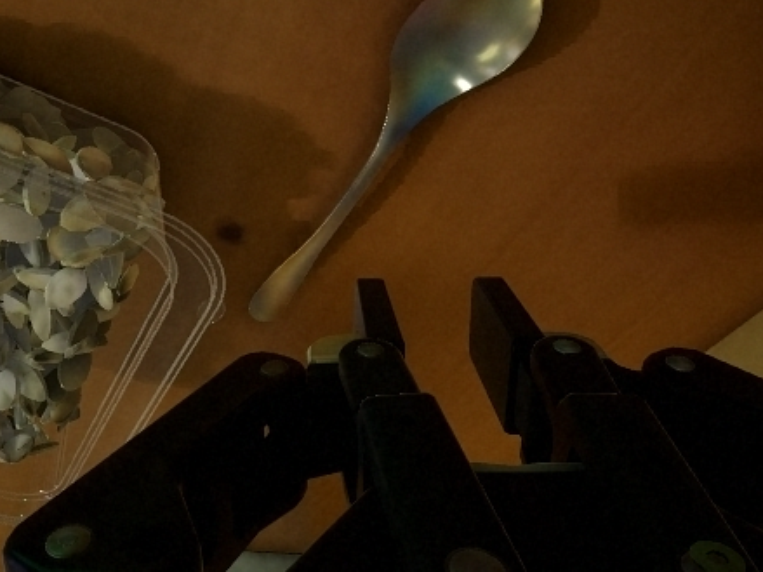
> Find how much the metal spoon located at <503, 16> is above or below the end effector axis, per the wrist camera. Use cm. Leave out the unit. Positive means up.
+7
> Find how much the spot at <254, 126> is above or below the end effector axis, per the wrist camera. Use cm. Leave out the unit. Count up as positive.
+3
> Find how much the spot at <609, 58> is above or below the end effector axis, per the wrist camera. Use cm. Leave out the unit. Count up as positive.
+6
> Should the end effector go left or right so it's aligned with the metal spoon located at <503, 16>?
right
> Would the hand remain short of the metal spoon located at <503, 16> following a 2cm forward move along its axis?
Yes.
